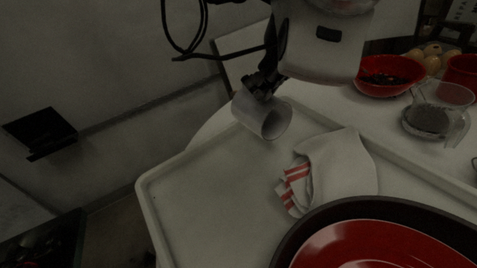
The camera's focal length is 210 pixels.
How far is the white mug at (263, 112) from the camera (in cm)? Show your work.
Real size ≈ 12.4 cm
Edge pixels: (235, 93), (286, 128)
Apparent size = √((286 − 235)² + (128 − 93)²) = 62 px
Distance from the camera = focal length × real size ÷ apparent size = 210 × 12.4 ÷ 62 = 42.0 cm
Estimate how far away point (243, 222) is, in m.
0.371
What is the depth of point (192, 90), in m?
1.186
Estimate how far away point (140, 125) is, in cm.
116.5
